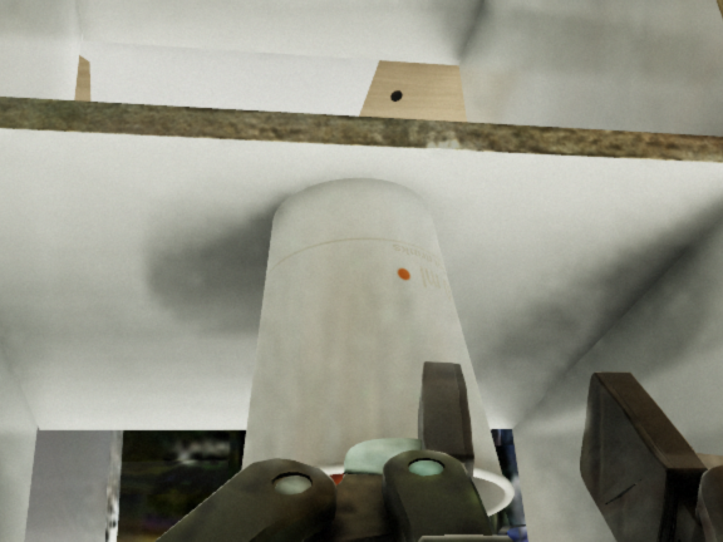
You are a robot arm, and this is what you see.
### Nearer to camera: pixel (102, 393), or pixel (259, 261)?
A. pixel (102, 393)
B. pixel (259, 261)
B

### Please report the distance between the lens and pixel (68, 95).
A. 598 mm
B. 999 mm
A

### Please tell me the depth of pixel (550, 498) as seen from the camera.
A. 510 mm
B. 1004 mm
A

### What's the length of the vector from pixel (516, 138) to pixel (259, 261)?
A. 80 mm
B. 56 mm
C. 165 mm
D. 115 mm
D

